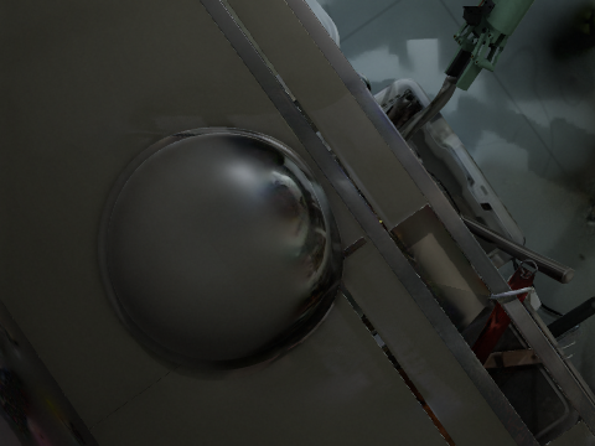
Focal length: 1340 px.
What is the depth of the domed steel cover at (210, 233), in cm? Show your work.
True size ~ 35.9 cm
Edge pixels: (163, 138), (272, 357)
Apparent size = sqrt((272 - 163)**2 + (357 - 138)**2) = 245 px
Depth = focal length * true size / apparent size = 1340 * 35.9 / 245 = 196.4 cm
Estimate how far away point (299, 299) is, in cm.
190.2
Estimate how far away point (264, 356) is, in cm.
195.4
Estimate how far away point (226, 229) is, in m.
1.877
